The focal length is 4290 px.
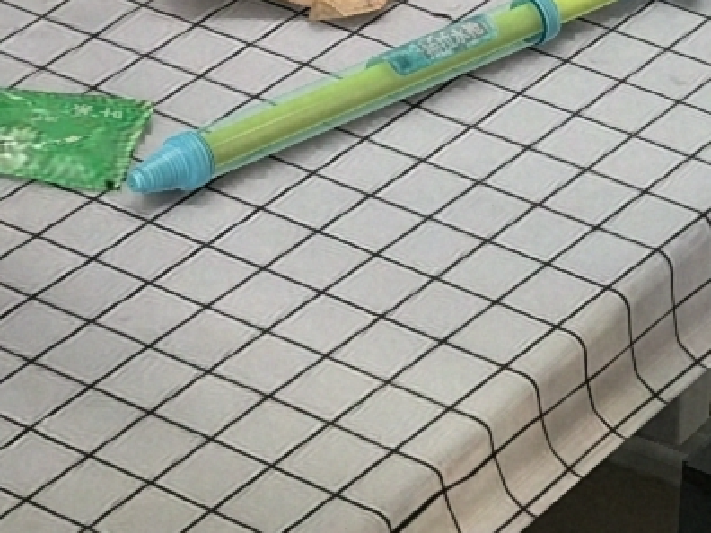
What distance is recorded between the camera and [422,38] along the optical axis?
7.869 ft

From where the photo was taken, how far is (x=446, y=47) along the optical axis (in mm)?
2396

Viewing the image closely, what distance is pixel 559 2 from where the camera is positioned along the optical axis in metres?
2.452

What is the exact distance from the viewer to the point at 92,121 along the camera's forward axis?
92.64 inches

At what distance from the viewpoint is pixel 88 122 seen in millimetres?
2351
